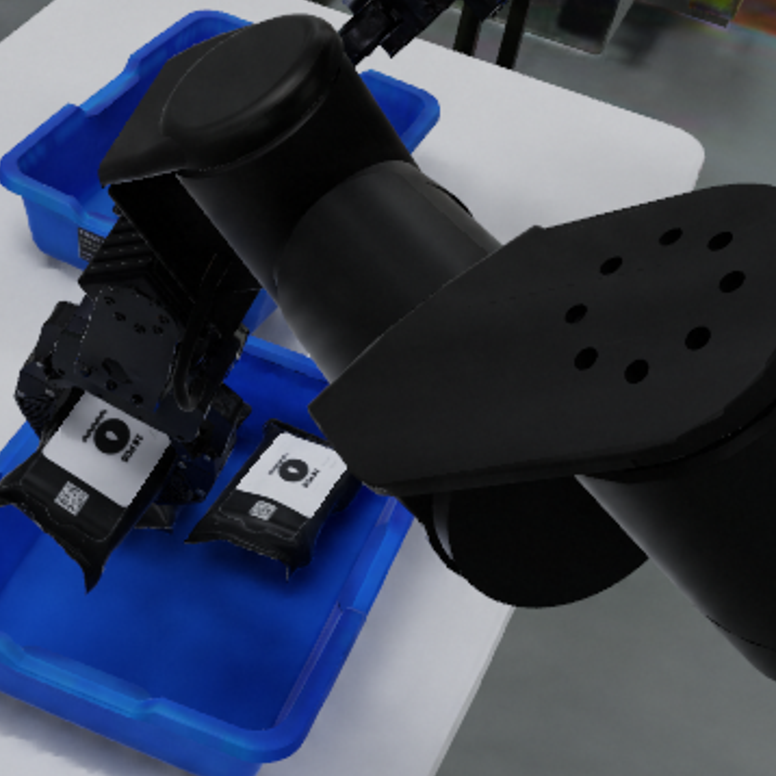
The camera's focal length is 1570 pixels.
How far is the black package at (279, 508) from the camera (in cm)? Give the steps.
True size ≈ 6.7 cm
Endpoints: (234, 477), (318, 535)
Size in pixels = √((318 - 234)² + (535 - 477)²) = 102 px
Distance = focal length × true size / size in pixels = 1570 × 6.7 / 102 = 103.1 cm
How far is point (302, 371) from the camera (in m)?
1.036
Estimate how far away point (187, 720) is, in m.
0.810
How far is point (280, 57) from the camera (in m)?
0.546
